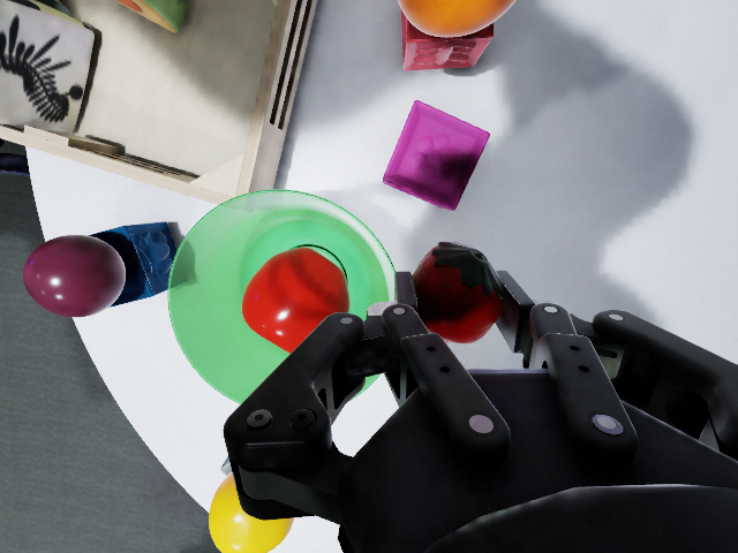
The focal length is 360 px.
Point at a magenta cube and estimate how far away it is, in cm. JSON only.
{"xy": [442, 165], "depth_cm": 24.1}
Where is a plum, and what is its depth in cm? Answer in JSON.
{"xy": [58, 264], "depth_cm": 21.5}
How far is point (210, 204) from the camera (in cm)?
30.4
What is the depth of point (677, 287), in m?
0.303
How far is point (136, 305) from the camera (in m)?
0.326
